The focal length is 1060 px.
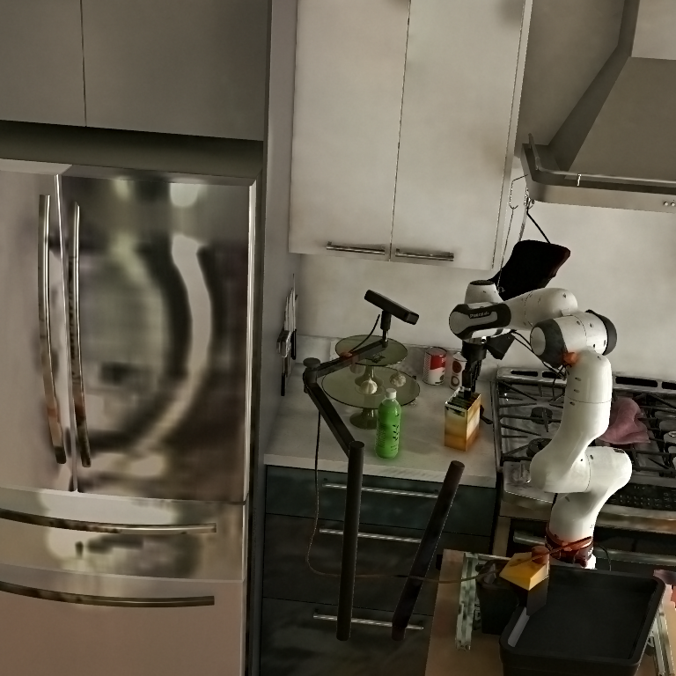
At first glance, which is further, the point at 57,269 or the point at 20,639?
the point at 20,639

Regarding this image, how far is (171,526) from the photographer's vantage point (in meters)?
2.862

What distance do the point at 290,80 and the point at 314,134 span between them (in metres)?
0.181

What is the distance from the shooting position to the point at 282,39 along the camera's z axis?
2.666m

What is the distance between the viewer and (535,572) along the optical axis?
2.412 m

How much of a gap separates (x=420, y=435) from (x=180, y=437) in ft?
2.567

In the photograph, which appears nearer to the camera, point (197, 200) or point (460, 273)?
point (197, 200)

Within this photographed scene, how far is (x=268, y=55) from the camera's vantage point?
248.6 centimetres

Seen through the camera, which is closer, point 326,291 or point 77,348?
point 77,348

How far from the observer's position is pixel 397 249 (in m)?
3.105

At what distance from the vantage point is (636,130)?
2906 millimetres

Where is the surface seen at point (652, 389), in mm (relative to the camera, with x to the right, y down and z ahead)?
(1028, 168, 3473)

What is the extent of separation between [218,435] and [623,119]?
4.574ft

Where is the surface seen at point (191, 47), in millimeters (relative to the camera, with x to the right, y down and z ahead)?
(-364, -719, 2638)

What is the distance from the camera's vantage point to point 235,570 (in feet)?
9.735

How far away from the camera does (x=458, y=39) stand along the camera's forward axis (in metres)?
2.861

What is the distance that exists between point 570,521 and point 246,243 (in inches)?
41.43
